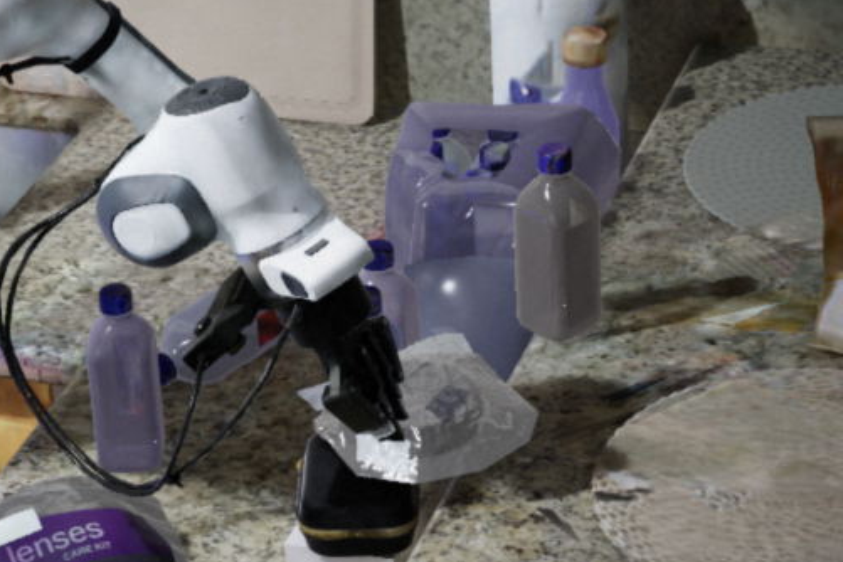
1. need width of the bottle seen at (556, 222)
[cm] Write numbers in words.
Eight centimetres.
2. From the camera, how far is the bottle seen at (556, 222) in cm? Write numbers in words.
Two hundred eighty-nine centimetres.
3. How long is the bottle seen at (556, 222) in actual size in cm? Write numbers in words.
Sixteen centimetres.
